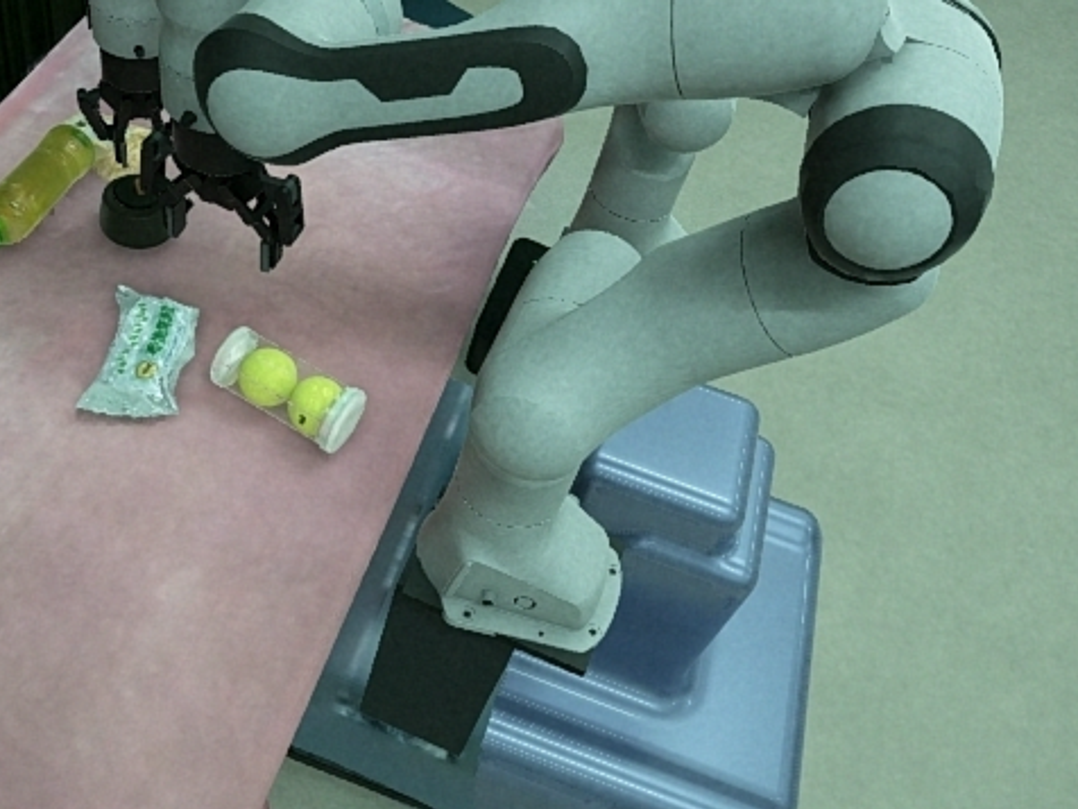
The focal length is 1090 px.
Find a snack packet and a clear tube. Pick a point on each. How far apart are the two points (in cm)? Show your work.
Snack packet: pixel (164, 336), depth ~ 123.8 cm
Clear tube: pixel (247, 361), depth ~ 119.9 cm
Offset in the image plane ~ 10.6 cm
Depth offset = 123.8 - 119.9 = 3.9 cm
Total distance = sqrt(offset in the image plane**2 + depth offset**2) = sqrt(10.6**2 + 3.9**2) = 11.3 cm
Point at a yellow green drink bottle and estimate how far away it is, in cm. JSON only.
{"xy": [44, 186], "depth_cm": 133.4}
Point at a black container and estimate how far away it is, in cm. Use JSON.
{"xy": [127, 227], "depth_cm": 133.8}
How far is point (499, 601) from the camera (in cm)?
110.7
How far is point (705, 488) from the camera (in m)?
1.25
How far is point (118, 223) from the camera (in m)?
1.34
